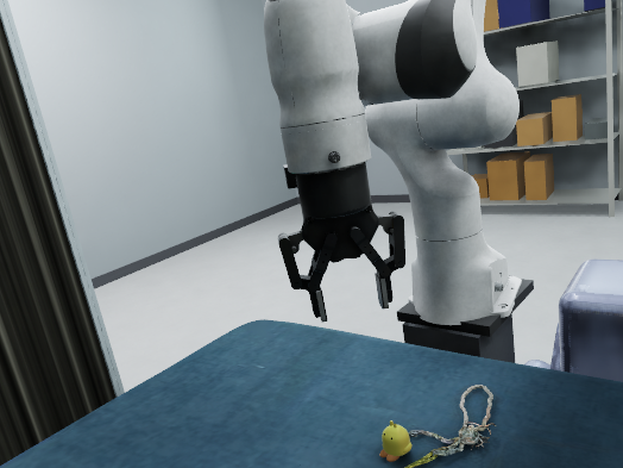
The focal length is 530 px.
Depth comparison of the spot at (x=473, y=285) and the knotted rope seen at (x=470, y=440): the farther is the spot at (x=473, y=285).
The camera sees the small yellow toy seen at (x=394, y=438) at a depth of 58.1 cm.
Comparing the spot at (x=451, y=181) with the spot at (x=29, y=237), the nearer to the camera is the spot at (x=451, y=181).
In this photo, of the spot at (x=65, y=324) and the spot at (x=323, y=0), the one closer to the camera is the spot at (x=323, y=0).
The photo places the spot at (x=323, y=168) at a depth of 51.1 cm.
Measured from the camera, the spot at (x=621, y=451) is 53.8 cm away.
